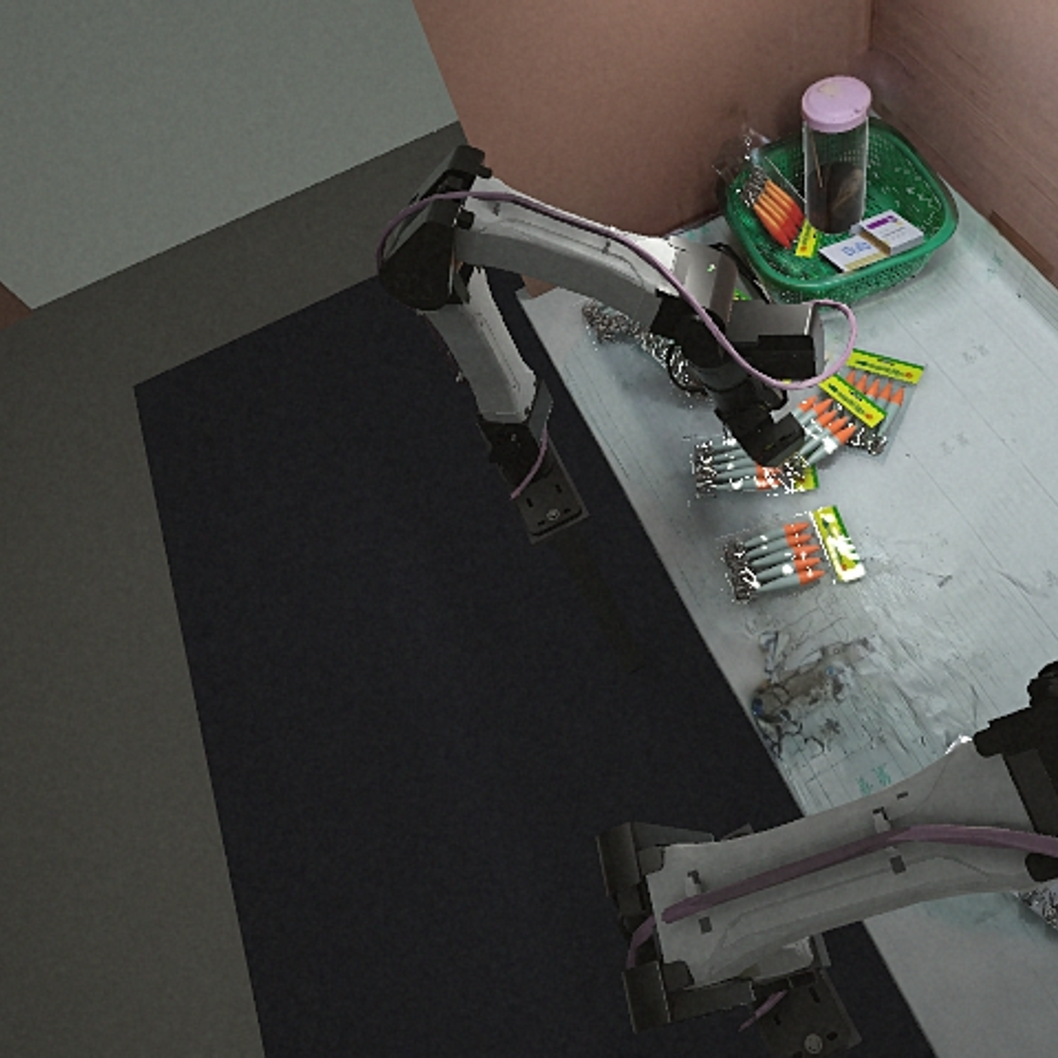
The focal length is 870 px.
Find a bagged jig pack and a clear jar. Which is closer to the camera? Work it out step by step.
Bagged jig pack: at (748, 556), depth ~ 101.3 cm
Clear jar: at (847, 184), depth ~ 117.0 cm
Depths: 101.3 < 117.0
Closer to the camera: bagged jig pack
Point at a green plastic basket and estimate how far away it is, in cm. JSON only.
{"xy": [929, 181], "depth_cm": 116.2}
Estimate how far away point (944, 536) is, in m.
1.009
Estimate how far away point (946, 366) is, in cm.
112.0
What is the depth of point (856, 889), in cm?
37.9
